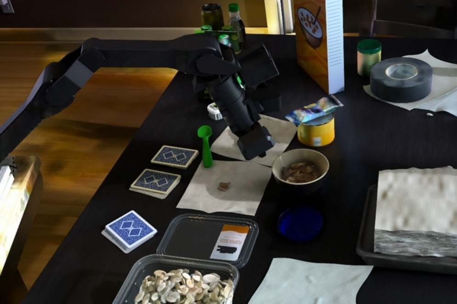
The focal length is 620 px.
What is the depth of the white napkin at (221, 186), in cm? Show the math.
Physical size: about 16.3 cm
Edges: (189, 184), (265, 189)
Apparent size = sqrt((265 - 189)^2 + (189 - 184)^2) = 76 px
Depth = focal length * physical size / apparent size = 620 * 16.3 / 76 = 133.0 cm
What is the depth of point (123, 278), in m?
1.101
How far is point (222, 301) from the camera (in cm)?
98.2
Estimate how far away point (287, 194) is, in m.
1.228
